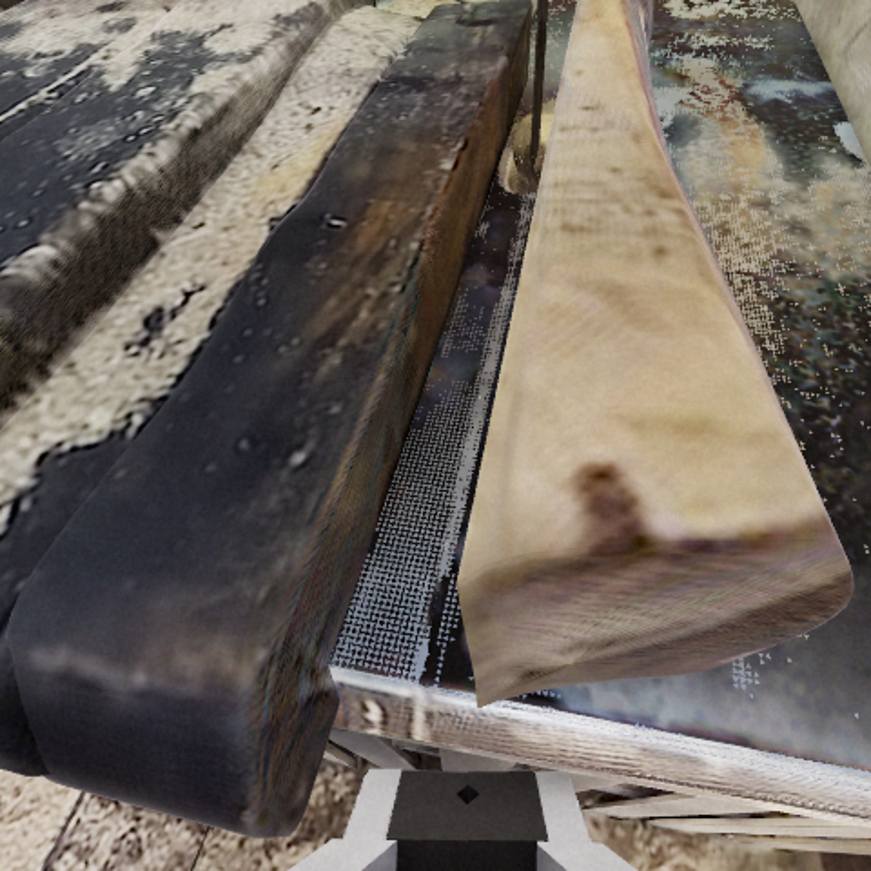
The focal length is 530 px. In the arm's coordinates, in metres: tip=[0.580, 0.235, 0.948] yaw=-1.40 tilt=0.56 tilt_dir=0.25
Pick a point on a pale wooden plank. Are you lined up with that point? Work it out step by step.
Pale wooden plank: at (646, 485)
Going straight down, the gripper lands at: (494, 818)
Gap right in the image ≈ 0.030 m
Gap up in the image ≈ 0.047 m
Image right, in the arm's axes = (cos(yaw), sin(yaw)) = (cos(-1.40), sin(-1.40)) = (0.170, -0.985)
Image up, in the arm's axes = (-sin(yaw), cos(yaw)) = (0.985, 0.170)
Move = gap right × image right + gap up × image up = 0.030 × (0.170, -0.985) + 0.047 × (0.985, 0.170) = (0.051, -0.022) m
Target = tip + move = (0.580, 0.235) + (0.051, -0.022) = (0.631, 0.213) m
Length of the move = √(0.051² + (-0.022)²) = 0.056 m
Lined up (within 0.02 m)? 0.056 ≥ 0.02, so no
